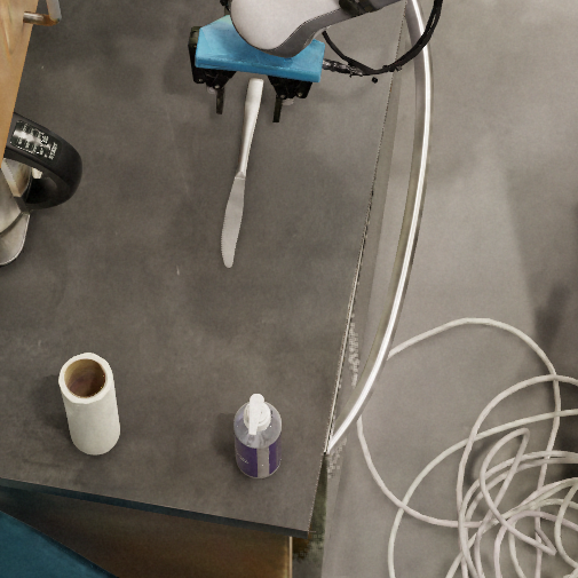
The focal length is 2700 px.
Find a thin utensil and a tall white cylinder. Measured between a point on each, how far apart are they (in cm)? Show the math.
Thin utensil: pixel (252, 86), depth ≈ 294.7 cm
Tall white cylinder: pixel (76, 381), depth ≈ 269.6 cm
Gap in the image plane ≈ 34.8 cm
Depth gap = 294.7 − 269.6 = 25.1 cm
Straight-line distance = √(gap in the image plane² + depth gap²) = √(34.8² + 25.1²) = 42.9 cm
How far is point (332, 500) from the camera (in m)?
3.29
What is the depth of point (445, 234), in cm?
381.8
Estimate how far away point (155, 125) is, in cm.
293.5
